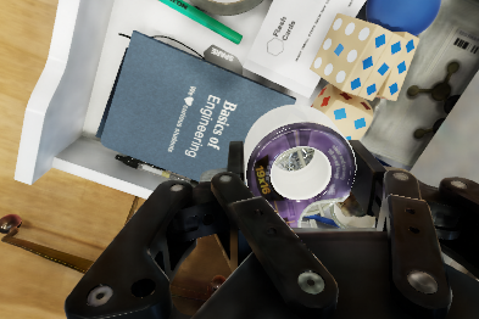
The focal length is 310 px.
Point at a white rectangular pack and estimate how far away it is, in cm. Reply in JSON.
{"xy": [290, 29], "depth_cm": 29.3}
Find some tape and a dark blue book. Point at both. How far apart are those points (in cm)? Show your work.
Tape: at (291, 206), depth: about 15.1 cm
Dark blue book: at (211, 102), depth: about 32.1 cm
Gap across the image: about 8.5 cm
Depth gap = 32.1 - 15.1 = 17.0 cm
Distance = sqrt(gap across the image^2 + depth gap^2) = sqrt(8.5^2 + 17.0^2) = 19.0 cm
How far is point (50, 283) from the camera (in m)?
1.107
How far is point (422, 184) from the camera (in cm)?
12.4
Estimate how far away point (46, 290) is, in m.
1.119
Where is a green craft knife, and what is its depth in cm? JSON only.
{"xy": [178, 3], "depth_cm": 30.6}
